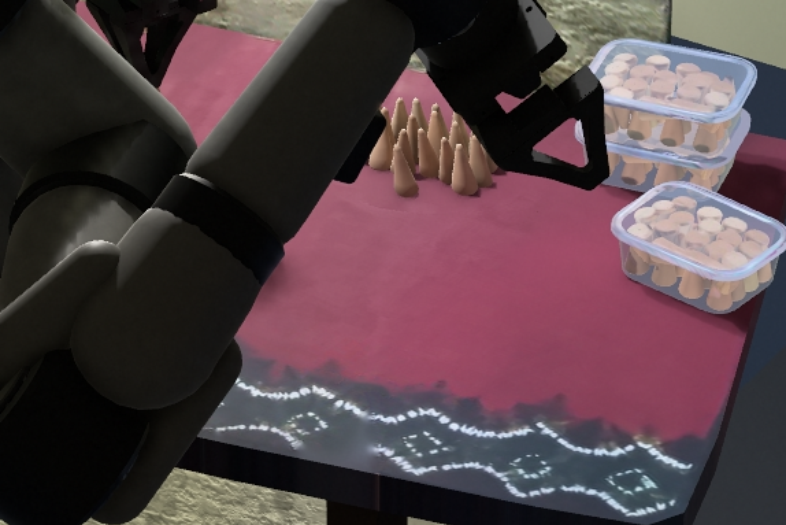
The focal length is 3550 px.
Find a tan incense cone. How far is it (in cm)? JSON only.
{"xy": [462, 169], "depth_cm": 257.6}
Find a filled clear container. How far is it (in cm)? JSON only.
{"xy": [705, 143], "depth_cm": 254.7}
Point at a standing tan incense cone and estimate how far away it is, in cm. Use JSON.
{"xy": [444, 176], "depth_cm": 259.2}
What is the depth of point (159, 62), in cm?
250.8
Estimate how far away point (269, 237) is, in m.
1.643
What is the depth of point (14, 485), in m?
1.634
